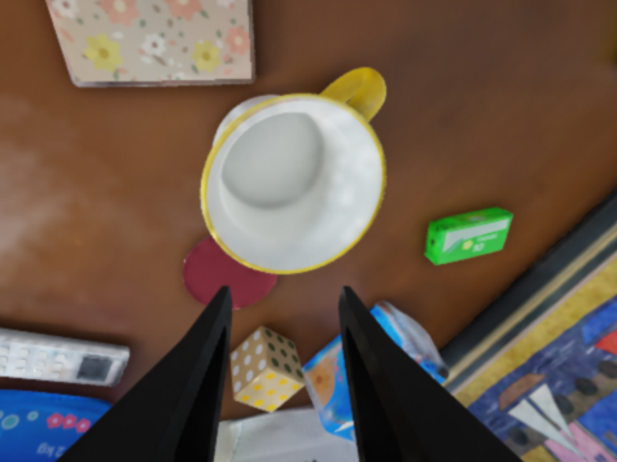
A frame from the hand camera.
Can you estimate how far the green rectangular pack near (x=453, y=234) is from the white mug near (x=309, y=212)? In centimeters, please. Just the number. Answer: 16.5
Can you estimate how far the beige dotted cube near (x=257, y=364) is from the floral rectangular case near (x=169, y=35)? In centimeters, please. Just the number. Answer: 27.5
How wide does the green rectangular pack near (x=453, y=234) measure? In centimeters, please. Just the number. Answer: 4.9
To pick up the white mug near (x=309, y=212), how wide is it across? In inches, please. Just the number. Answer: 3.8
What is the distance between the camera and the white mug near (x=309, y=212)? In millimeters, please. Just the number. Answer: 220
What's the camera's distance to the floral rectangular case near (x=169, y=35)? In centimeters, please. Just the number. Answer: 16.7
